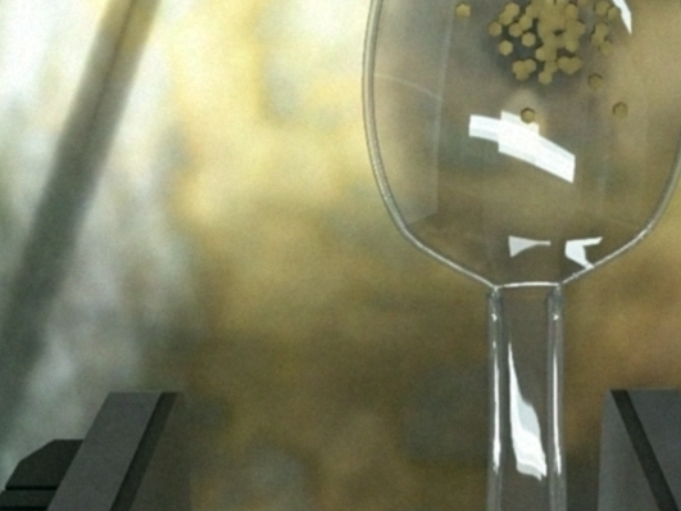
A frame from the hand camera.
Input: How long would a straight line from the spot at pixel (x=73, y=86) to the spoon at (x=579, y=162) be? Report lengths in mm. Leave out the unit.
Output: 52
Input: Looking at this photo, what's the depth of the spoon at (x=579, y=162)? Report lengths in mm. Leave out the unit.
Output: 160
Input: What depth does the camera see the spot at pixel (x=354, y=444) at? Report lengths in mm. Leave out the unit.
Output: 170
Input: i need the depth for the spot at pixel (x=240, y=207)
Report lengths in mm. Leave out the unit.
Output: 164
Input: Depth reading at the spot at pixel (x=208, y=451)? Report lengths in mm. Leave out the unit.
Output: 171
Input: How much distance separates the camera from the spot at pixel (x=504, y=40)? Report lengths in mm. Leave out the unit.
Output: 156
